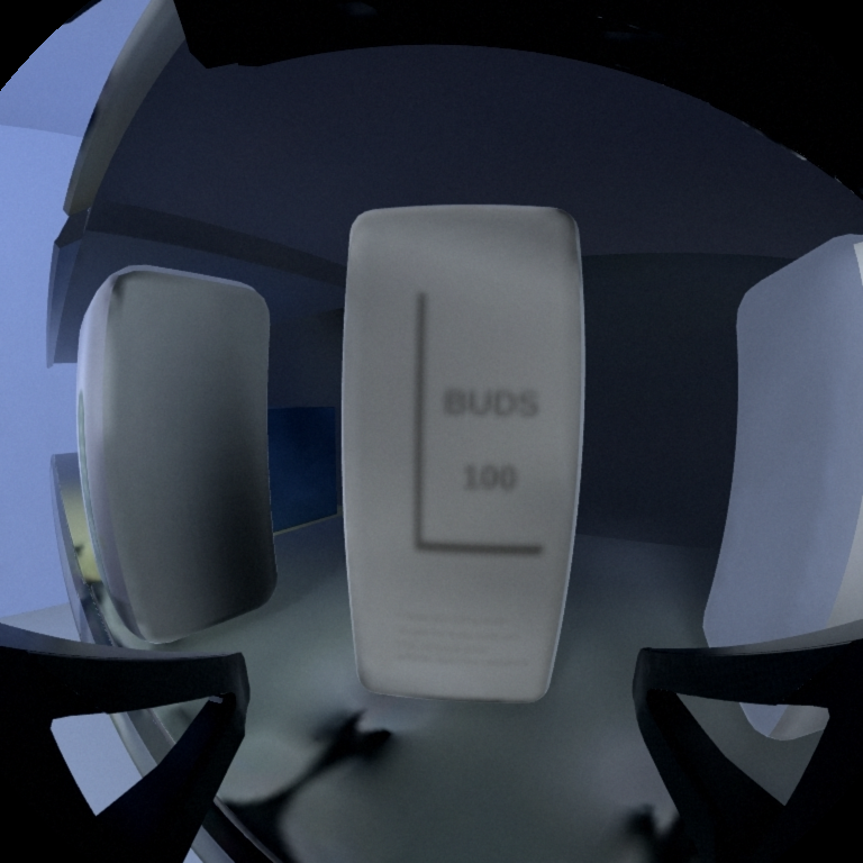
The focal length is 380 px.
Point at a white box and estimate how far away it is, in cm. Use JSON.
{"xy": [436, 360], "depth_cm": 10.1}
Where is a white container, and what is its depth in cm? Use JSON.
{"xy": [206, 421], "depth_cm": 13.1}
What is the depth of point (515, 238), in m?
0.095
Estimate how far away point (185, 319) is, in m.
0.119
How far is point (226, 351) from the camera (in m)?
0.136
